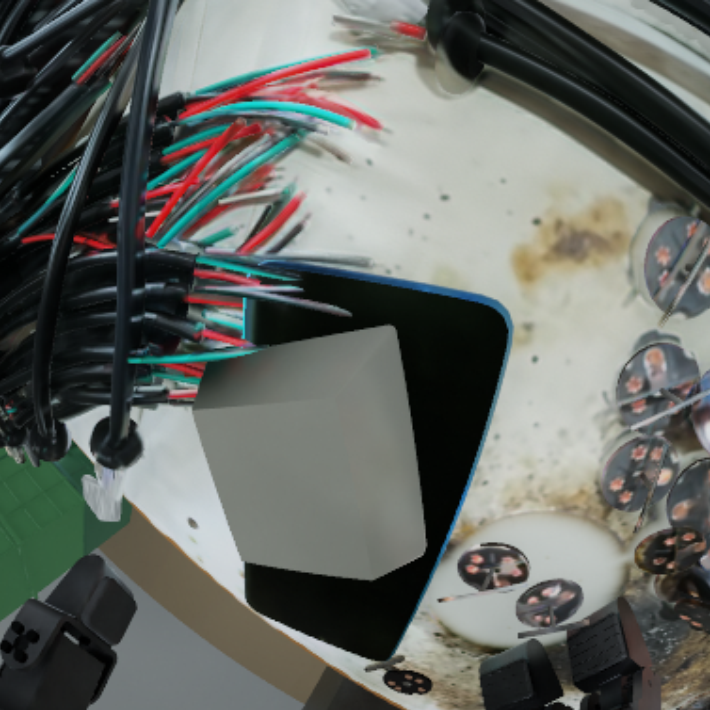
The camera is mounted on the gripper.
1. Ignore everything else; how wide is the grey rectangular block? Answer in a sentence.
To fit around the grey rectangular block, the fingers should spread 5.7 cm.
2. What depth would a depth sensor at the camera report for the phone located at (456, 383)? Answer in a sentence.
Along the camera's viewing axis, the phone located at (456, 383) is 9.5 cm out.
